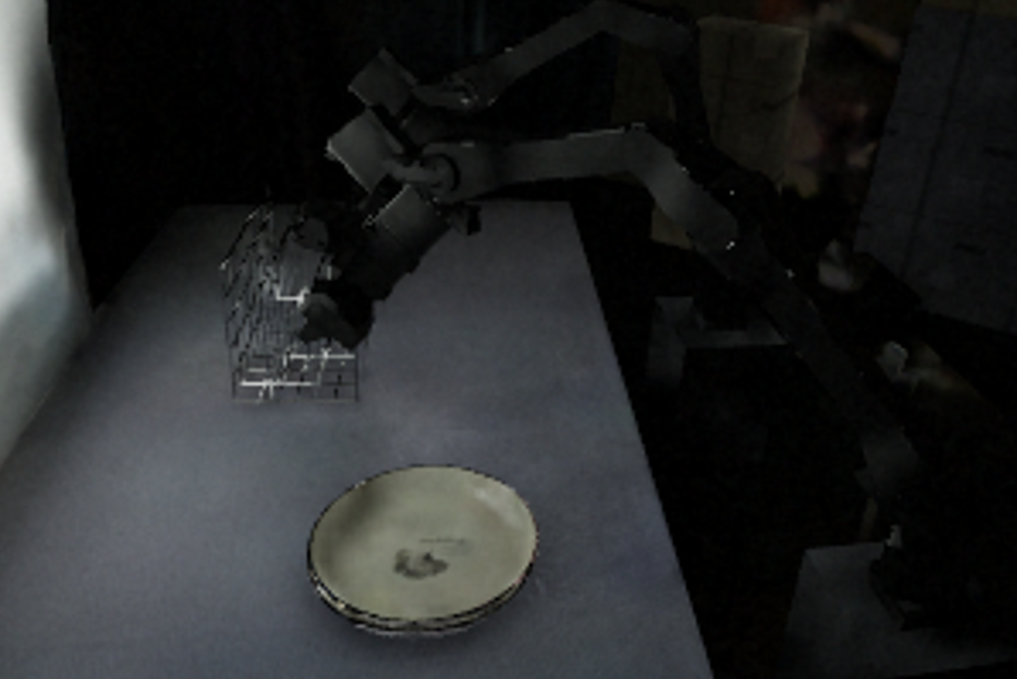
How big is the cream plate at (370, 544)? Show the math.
True size ≈ 18.1 cm
Opposite edges: (308, 545), (539, 545)
Size in pixels = 539 - 308 = 231 px
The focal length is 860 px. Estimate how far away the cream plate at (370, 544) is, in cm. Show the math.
Distance = focal length · true size / size in pixels = 860 · 18.1 / 231 = 67.4 cm
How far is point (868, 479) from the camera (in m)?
0.669
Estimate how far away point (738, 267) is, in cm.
64.9
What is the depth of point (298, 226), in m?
0.766
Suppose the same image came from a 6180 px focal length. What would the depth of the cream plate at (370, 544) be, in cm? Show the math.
Distance = focal length · true size / size in pixels = 6180 · 18.1 / 231 = 484.2 cm
